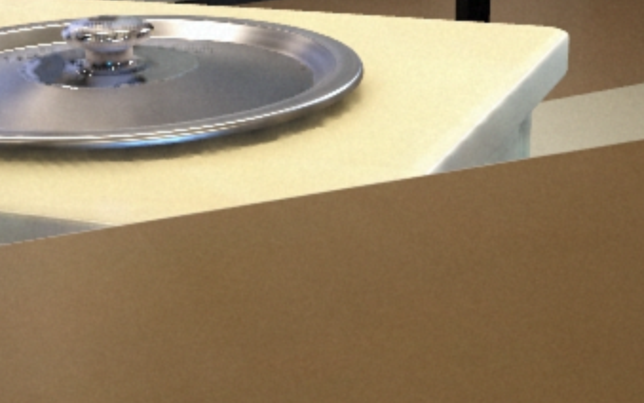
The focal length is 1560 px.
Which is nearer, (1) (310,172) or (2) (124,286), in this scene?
(2) (124,286)

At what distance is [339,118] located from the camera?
0.920 ft

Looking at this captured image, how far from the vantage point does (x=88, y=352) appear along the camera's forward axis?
0.153 metres

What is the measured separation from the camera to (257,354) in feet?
0.504

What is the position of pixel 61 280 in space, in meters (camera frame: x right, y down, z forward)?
(-0.029, 0.009, 0.170)

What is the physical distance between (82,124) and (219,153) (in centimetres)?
2.8

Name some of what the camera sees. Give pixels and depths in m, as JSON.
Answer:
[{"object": "steel pot lid", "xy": [187, 76], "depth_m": 0.293}]

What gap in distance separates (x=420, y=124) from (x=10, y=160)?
72 mm

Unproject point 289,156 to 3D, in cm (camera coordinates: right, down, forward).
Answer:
(-0.5, -0.7, 25.9)

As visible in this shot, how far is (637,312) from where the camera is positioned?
16.4 centimetres

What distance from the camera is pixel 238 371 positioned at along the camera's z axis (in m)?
0.150

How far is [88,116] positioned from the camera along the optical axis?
275 mm

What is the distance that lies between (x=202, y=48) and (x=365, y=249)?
14.9 centimetres

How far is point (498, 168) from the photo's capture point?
0.676 feet

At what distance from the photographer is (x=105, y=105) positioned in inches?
11.00
